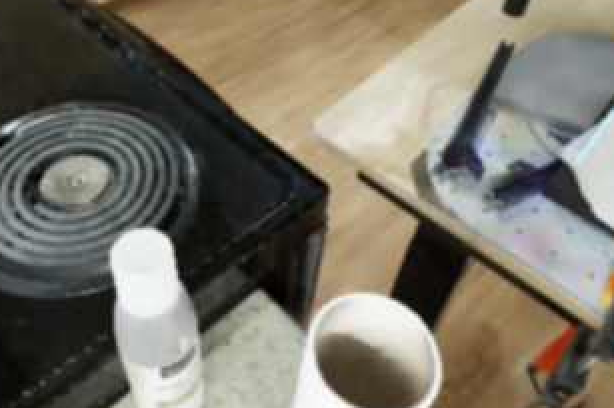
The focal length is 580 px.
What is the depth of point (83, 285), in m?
0.48
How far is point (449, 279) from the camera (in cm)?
79.8
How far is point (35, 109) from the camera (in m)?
0.62
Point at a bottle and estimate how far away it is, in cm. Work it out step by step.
Pixel: (157, 393)
Endpoints: (126, 371), (199, 349)
Span in pixels = sqrt((199 - 126)^2 + (371 - 349)^2) = 76 px
True span ≈ 4.9 cm
Depth = focal length * true span / span in pixels = 580 * 4.9 / 76 = 37.4 cm
